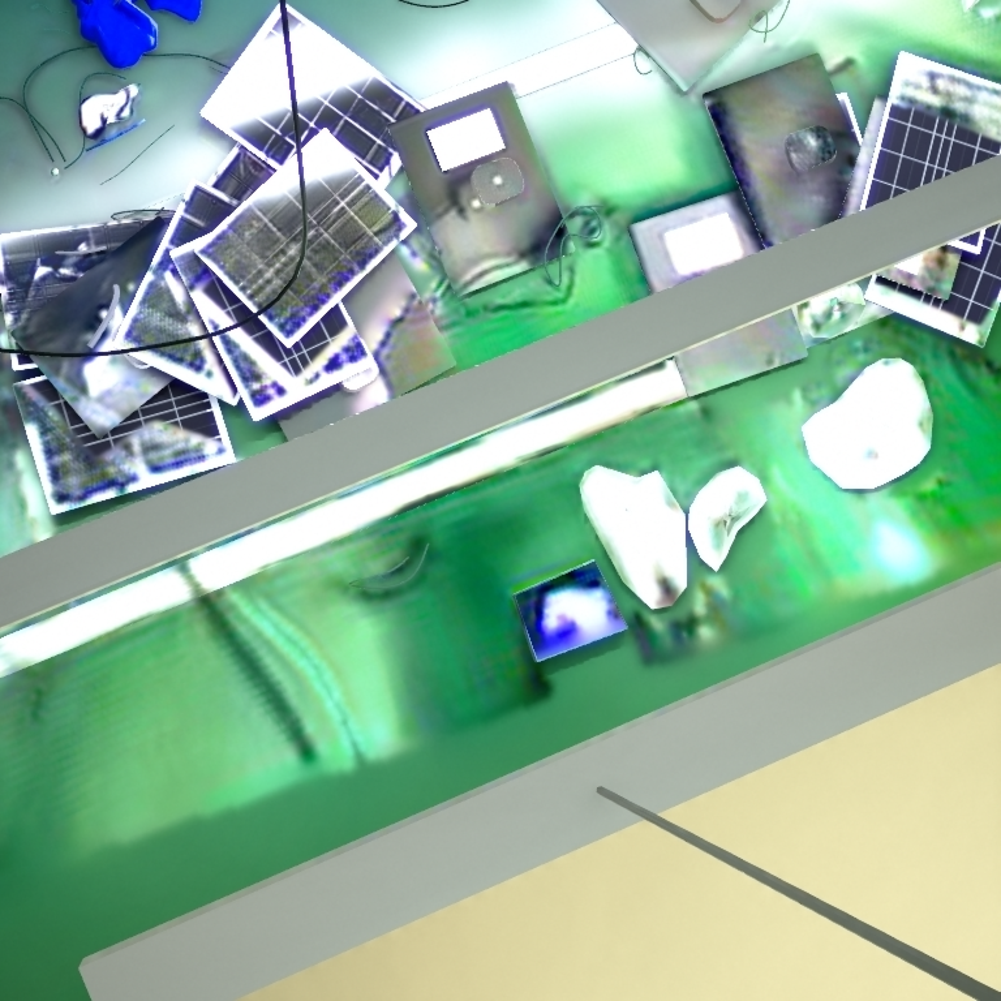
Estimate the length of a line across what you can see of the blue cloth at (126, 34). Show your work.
Physical span ≈ 9.3 cm
Endpoints: (80, 34), (157, 34)
Apparent span = 157 − 80 = 77 px
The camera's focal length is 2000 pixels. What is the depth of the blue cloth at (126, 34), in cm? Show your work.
Depth = focal length × physical span / apparent span = 2000 × 9.3 / 77 = 241.6 cm
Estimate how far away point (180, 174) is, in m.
2.48
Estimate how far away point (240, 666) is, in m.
2.46
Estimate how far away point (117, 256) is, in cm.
244.4
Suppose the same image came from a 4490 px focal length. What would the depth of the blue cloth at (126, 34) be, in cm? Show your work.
Depth = focal length × physical span / apparent span = 4490 × 9.3 / 77 = 542.3 cm
